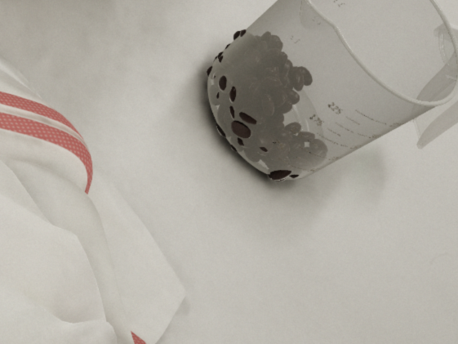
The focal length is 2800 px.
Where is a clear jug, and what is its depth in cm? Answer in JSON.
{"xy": [340, 75], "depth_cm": 118.2}
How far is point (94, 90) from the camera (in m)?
1.19
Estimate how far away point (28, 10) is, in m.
1.19
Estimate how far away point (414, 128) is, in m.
1.34
